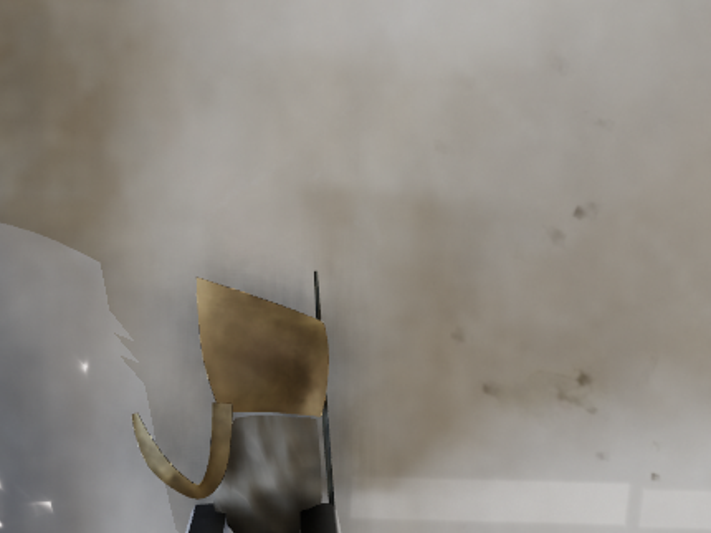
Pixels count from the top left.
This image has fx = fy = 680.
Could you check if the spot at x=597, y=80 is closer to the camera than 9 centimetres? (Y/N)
N
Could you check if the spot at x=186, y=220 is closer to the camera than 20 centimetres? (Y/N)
Y
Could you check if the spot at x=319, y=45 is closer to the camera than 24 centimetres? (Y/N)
Y
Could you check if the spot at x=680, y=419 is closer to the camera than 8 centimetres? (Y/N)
N
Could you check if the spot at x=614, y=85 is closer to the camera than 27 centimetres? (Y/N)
Y
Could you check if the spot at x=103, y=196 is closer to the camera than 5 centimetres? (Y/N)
N
